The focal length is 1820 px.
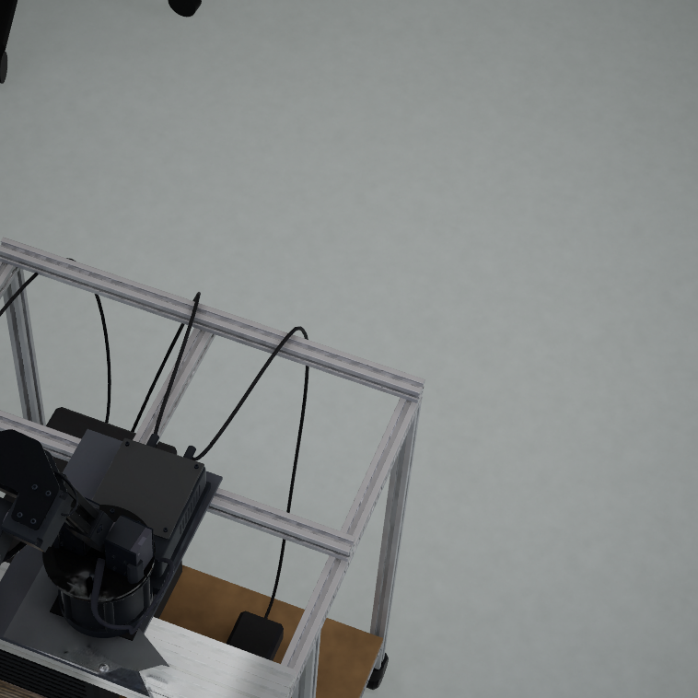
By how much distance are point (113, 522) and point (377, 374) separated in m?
0.395

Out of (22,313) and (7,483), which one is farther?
(22,313)

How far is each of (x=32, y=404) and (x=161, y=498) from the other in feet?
1.722

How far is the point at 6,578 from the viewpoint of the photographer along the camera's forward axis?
5.782 feet

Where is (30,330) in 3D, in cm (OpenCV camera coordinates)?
(-37.6, -2.2, 214.6)

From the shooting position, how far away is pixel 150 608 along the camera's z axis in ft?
5.429

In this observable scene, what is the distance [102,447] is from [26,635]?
223 mm

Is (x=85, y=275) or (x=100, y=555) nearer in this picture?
(x=100, y=555)

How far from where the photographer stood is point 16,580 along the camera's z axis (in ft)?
5.780

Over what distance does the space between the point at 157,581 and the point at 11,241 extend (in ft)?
1.555

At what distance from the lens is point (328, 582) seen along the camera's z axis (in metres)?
1.815

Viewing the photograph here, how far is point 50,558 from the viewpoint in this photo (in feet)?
5.513

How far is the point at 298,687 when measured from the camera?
73.69 inches

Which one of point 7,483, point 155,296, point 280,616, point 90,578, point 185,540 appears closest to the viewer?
point 7,483

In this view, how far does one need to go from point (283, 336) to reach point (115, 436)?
32.1 cm

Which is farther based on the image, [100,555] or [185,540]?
[185,540]

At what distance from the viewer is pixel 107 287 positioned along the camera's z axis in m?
1.990

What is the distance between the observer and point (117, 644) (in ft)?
5.663

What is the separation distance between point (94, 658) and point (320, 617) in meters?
0.226

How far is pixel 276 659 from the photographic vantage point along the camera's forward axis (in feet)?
7.685

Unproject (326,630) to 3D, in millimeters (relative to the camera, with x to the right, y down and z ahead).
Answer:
(-29, 367, 2371)

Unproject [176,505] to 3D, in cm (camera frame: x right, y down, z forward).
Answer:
(-16.8, 15.2, 176.5)

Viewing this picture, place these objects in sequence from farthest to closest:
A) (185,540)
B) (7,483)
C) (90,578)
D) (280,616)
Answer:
(280,616) > (185,540) > (90,578) > (7,483)
